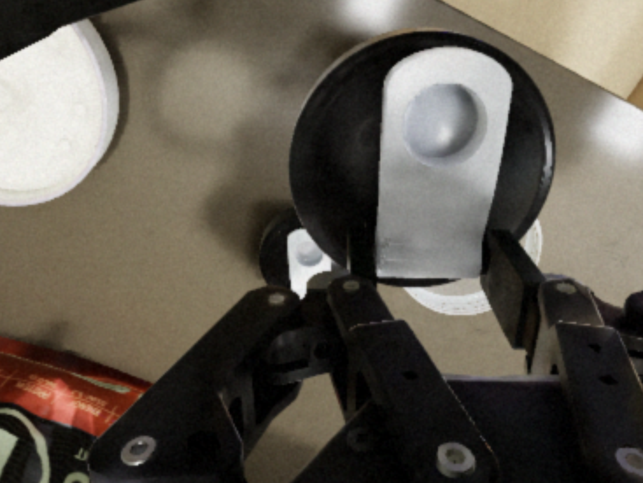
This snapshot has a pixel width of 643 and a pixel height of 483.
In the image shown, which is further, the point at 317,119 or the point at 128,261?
the point at 128,261

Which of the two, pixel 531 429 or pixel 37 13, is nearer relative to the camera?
pixel 37 13

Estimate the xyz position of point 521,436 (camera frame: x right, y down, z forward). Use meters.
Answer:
(0.033, 0.032, 0.082)

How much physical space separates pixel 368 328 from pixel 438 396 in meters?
0.022

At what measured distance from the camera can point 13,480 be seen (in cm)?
39.2

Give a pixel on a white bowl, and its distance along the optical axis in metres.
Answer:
[107,100], 0.333 metres

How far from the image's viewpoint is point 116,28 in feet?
1.232

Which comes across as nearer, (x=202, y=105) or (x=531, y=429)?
(x=531, y=429)

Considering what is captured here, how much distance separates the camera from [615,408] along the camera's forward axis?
0.079 m

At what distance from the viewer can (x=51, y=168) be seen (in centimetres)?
36.8

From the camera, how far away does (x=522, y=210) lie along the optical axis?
0.573 feet

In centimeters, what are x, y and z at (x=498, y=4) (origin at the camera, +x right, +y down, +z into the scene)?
(18.6, -24.9, 51.2)

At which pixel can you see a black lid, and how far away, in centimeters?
[470, 112], 14.4 centimeters

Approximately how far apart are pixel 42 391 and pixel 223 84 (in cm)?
30.8

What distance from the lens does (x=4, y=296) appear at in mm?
484

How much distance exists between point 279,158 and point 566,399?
35.2cm

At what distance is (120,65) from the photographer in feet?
1.270

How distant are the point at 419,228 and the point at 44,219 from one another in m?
0.404

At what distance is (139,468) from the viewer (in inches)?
2.95
